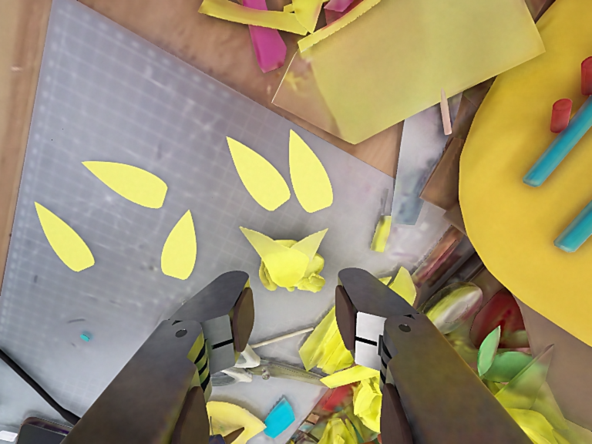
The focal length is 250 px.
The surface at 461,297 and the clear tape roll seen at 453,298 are 7 mm apart.
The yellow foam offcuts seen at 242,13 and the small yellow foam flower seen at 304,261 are 154 mm apart.
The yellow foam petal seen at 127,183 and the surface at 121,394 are 142 mm apart.
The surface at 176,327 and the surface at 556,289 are 181 mm apart.
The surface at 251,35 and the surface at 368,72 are 74 mm apart.
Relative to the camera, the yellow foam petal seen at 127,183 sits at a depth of 180 mm.
